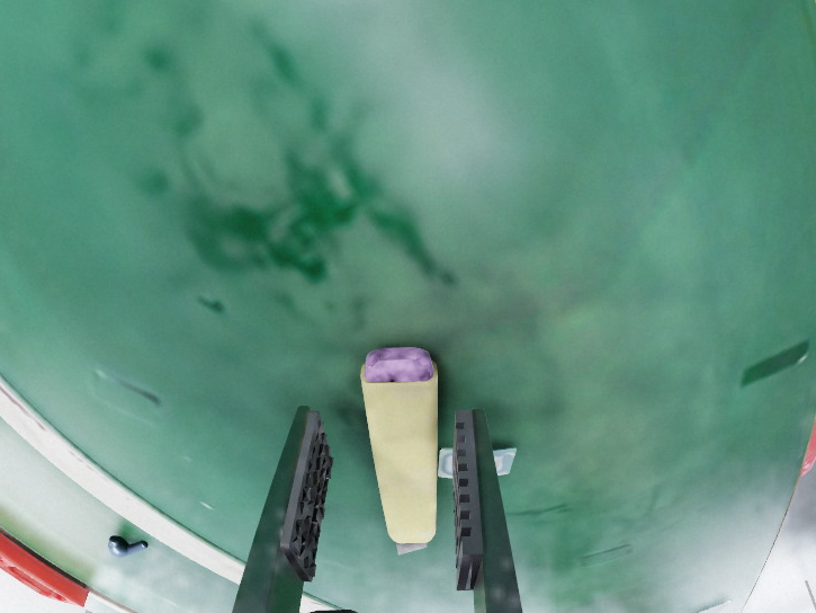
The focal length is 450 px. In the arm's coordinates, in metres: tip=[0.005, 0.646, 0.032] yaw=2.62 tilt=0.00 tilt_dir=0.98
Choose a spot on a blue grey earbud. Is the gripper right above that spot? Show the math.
Blue grey earbud: at (116, 545)
Where the gripper would land: (393, 426)
Gap right in the image ≈ -0.202 m
Gap up in the image ≈ -0.170 m
Image right, in the arm's axes = (cos(yaw), sin(yaw)) = (cos(2.62), sin(2.62)) = (-0.867, 0.498)
Image up, in the arm's axes = (-sin(yaw), cos(yaw)) = (-0.498, -0.867)
Move = gap right × image right + gap up × image up = -0.202 × (-0.867, 0.498) + (-0.170) × (-0.498, -0.867) = (0.260, 0.047) m
Goal = tip + move = (0.005, 0.646) + (0.260, 0.047) = (0.265, 0.693) m
Distance to move = √(0.260² + 0.047²) = 0.264 m
Lined up (within 0.02 m)? 0.264 ≥ 0.02, so no
